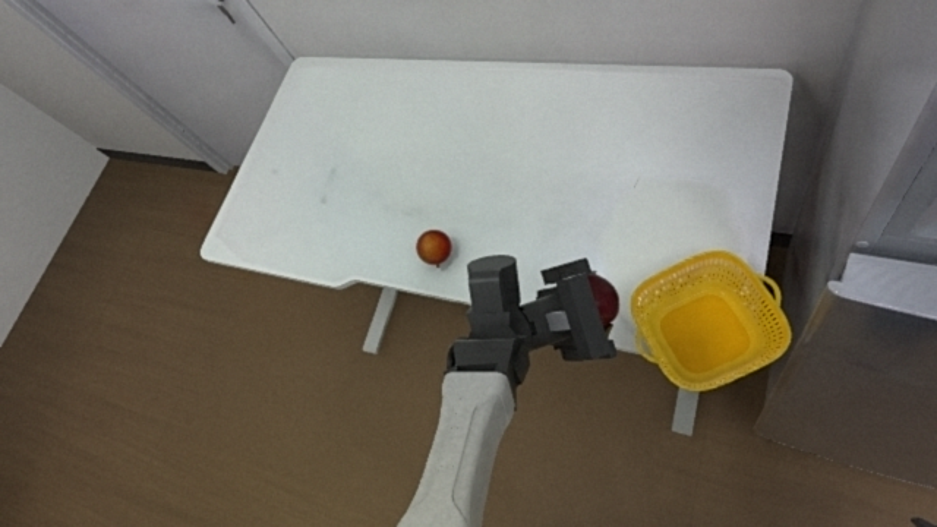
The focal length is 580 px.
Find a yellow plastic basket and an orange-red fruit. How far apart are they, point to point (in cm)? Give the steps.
Yellow plastic basket: pixel (715, 321), depth ≈ 96.4 cm
Orange-red fruit: pixel (435, 240), depth ≈ 111.6 cm
Offset across the image ≈ 49.2 cm
Depth offset = 111.6 - 96.4 = 15.2 cm
Straight-line distance = √(offset across the image² + depth offset²) = √(49.2² + 15.2²) = 51.5 cm
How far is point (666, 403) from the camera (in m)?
1.66
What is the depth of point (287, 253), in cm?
130.5
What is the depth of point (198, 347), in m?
2.26
